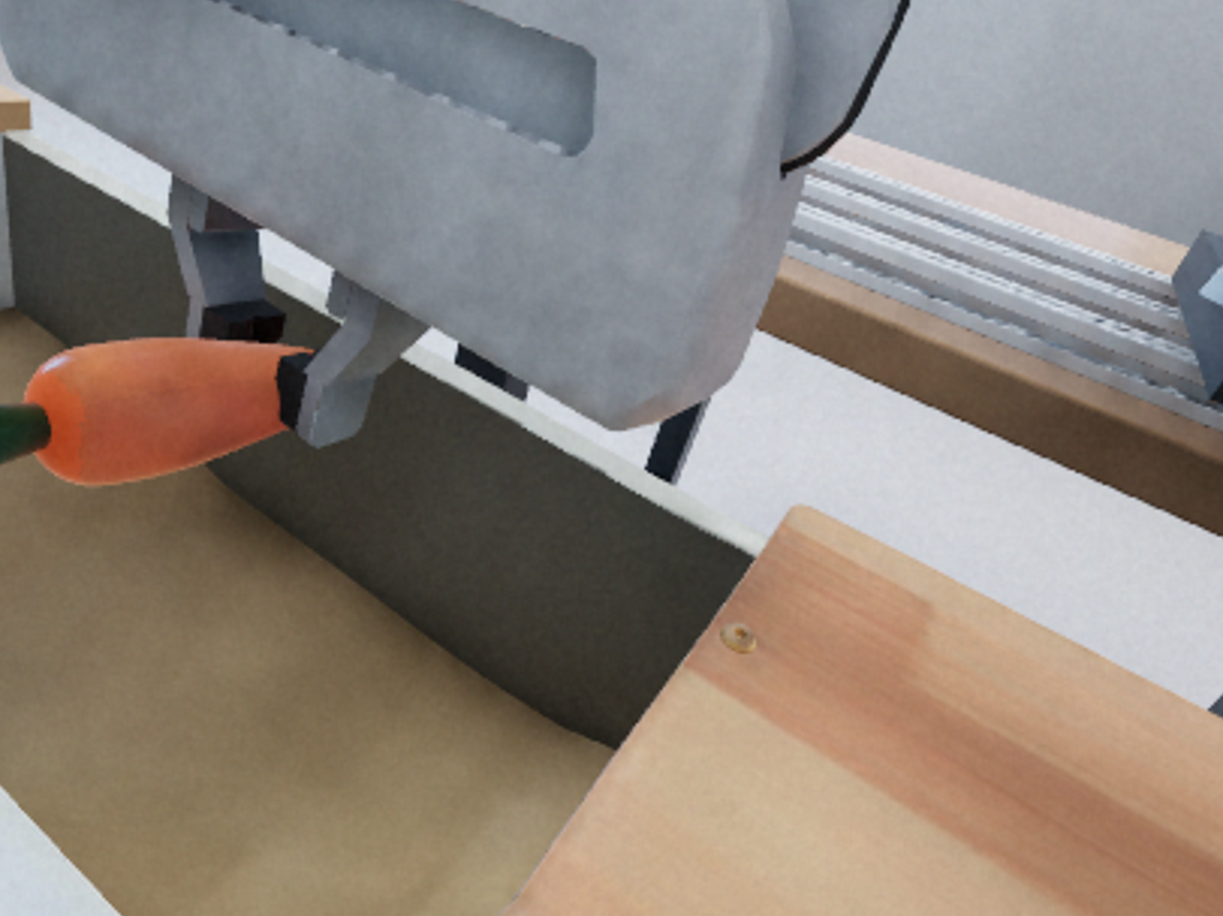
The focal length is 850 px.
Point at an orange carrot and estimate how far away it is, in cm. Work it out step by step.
Location: (112, 435)
Endpoints: (67, 349), (82, 484)
Span in the image = √((82 − 67)² + (484 − 349)²) = 136 px
Real span ≈ 2.6 cm
Distance from the camera = focal length × real span / span in the image = 850 × 2.6 / 136 = 16.2 cm
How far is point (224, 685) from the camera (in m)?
0.247
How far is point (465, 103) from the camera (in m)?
0.144
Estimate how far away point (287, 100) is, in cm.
16.3
